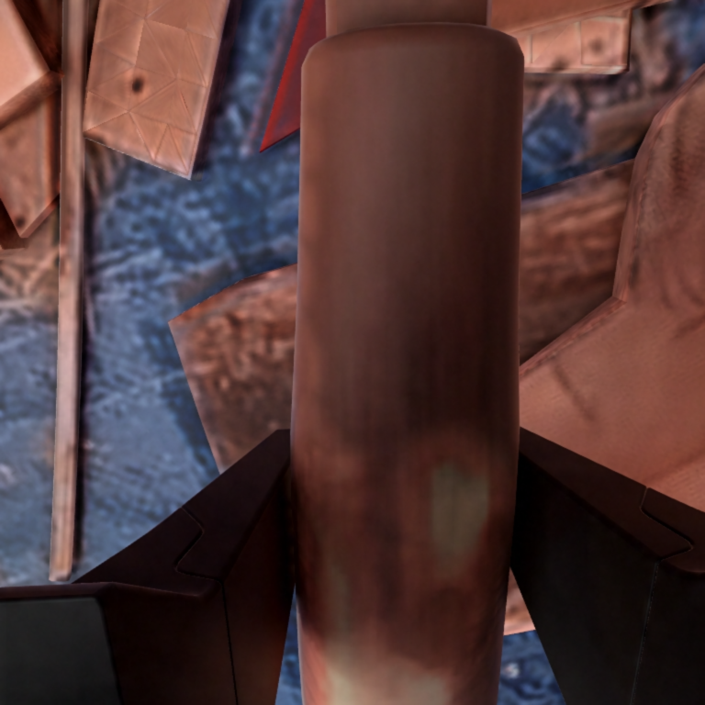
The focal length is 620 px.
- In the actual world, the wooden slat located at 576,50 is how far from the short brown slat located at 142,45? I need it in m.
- About 0.111m.
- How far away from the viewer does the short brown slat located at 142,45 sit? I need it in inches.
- About 6.4in.
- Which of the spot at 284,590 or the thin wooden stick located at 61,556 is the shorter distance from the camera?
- The spot at 284,590.
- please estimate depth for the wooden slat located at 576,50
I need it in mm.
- About 150mm.
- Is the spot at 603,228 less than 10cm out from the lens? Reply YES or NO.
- NO.
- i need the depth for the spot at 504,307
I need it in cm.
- About 7.5cm.
